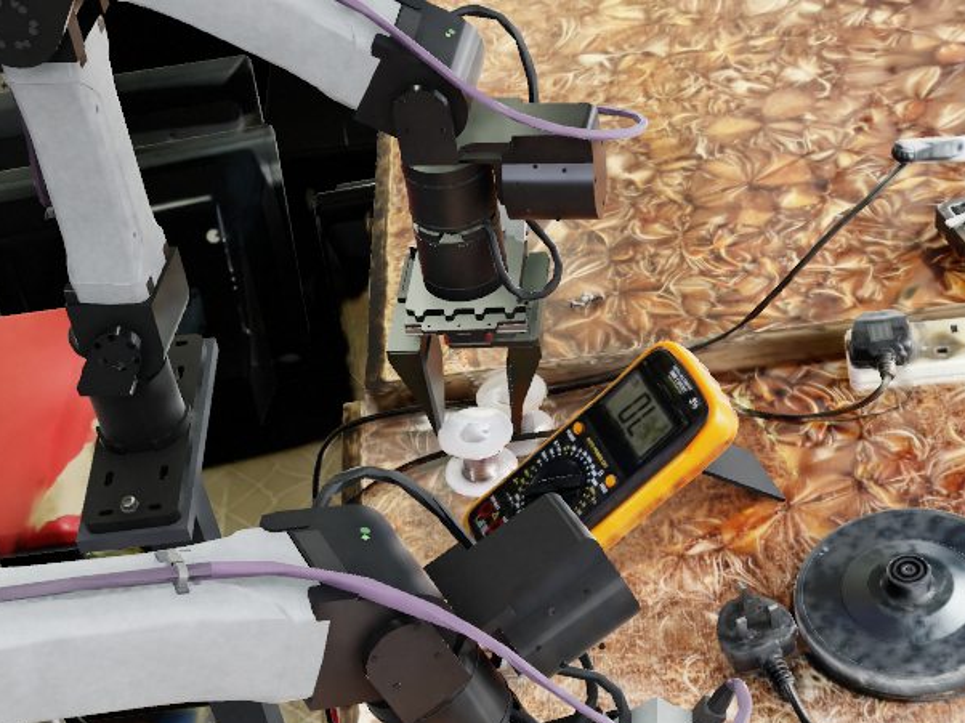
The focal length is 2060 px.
Checking: how far is the orange digital multimeter at <678, 435> from my camera right now (feet)?
Answer: 4.2 feet
For the log: distance between the black cord at <706, 345> and the orange digital multimeter at <678, 435> (feet)?
Answer: 0.6 feet
Quick one: is the black plug at <892, 337> under 0.07 feet wide? (Y/N)
Answer: N
depth of the black cord at <706, 345>
(Unit: feet)
Answer: 4.8 feet
